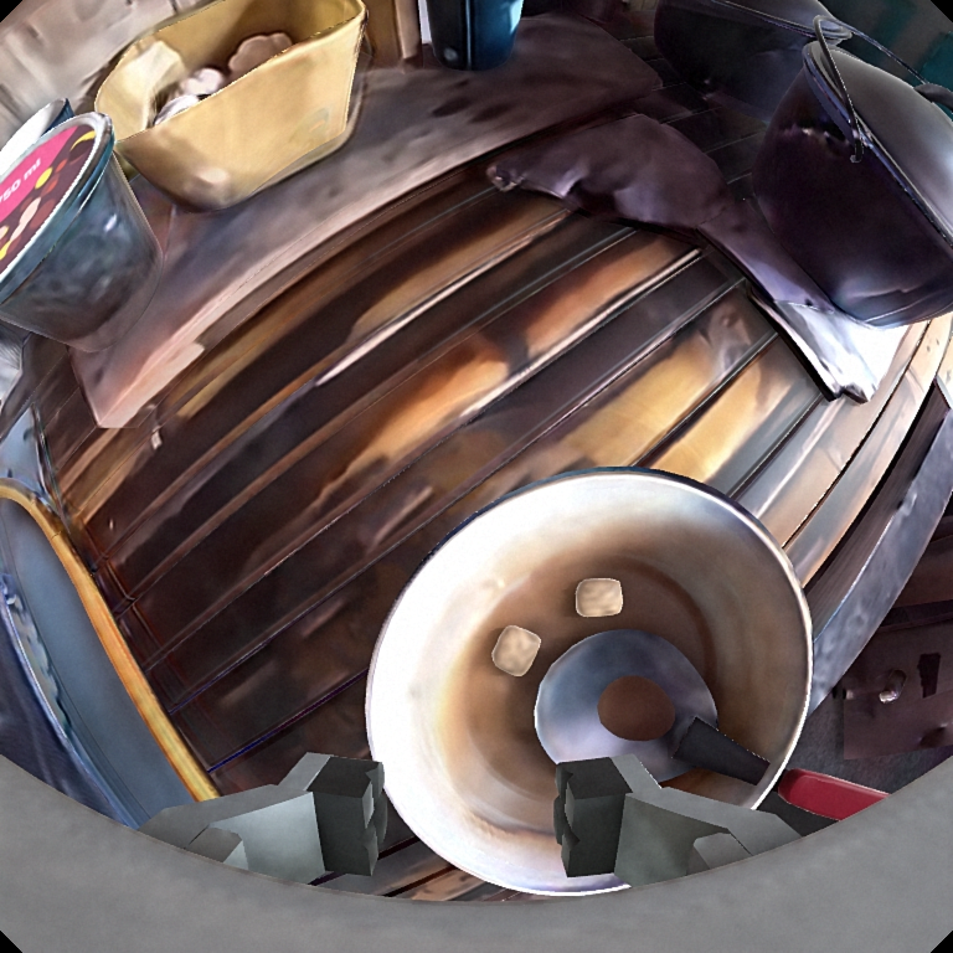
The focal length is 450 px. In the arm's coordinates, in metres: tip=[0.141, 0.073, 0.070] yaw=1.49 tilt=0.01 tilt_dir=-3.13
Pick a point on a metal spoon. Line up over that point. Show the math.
Metal spoon: at (562, 699)
Spot straight below the gripper: (474, 657)
Error right in the picture ≈ 0.039 m
Error up in the picture ≈ -0.020 m
Picture right, in the arm's axes = (cos(yaw), sin(yaw)) = (cos(1.49), sin(1.49)) = (0.081, 0.997)
Picture up, in the arm's axes = (-sin(yaw), cos(yaw)) = (-0.997, 0.081)
Move = error right × picture right + error up × picture up = 0.039 × (0.081, 0.997) + (-0.020) × (-0.997, 0.081) = (0.023, 0.037) m
New position = tip + move = (0.141, 0.073) + (0.023, 0.037) = (0.164, 0.110) m
Distance to move = √(0.023² + 0.037²) = 0.044 m
Already lined up (within 0.02 m)? 0.044 ≥ 0.02, so no
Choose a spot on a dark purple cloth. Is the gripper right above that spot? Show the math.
Dark purple cloth: at (645, 173)
Spot straight below the gripper: (474, 657)
Error right in the picture ≈ 0.112 m
Error up in the picture ≈ 0.282 m
Picture right, in the arm's axes = (cos(yaw), sin(yaw)) = (cos(1.49), sin(1.49)) = (0.081, 0.997)
Picture up, in the arm's axes = (-sin(yaw), cos(yaw)) = (-0.997, 0.081)
Move = error right × picture right + error up × picture up = 0.112 × (0.081, 0.997) + 0.282 × (-0.997, 0.081) = (-0.272, 0.135) m
New position = tip + move = (0.141, 0.073) + (-0.272, 0.135) = (-0.131, 0.208) m
Distance to move = √((-0.272)² + 0.135²) = 0.304 m
Lined up (within 0.02 m)? 0.304 ≥ 0.02, so no
